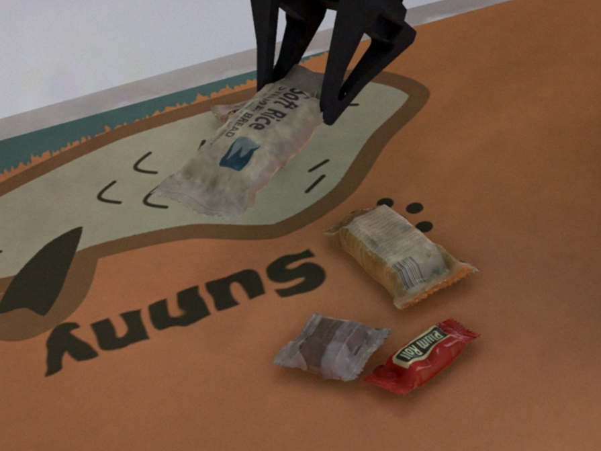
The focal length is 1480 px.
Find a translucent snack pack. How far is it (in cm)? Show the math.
Location: (320, 334)
Endpoints: (325, 379), (337, 319)
Apparent size = √((337 - 325)² + (379 - 319)²) = 61 px
Physical size ≈ 3.4 cm
Distance from the camera = focal length × physical size / apparent size = 1480 × 3.4 / 61 = 82.5 cm
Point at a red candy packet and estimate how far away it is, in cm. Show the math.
Location: (401, 375)
Endpoints: (409, 340), (435, 375)
Apparent size = √((435 - 409)² + (375 - 340)²) = 44 px
Physical size ≈ 2.4 cm
Distance from the camera = focal length × physical size / apparent size = 1480 × 2.4 / 44 = 80.7 cm
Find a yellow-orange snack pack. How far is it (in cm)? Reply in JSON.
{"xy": [373, 230], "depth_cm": 85.1}
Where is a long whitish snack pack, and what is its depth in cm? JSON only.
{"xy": [261, 124], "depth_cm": 83.8}
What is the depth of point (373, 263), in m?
0.84
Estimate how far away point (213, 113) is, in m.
0.98
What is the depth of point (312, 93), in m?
0.88
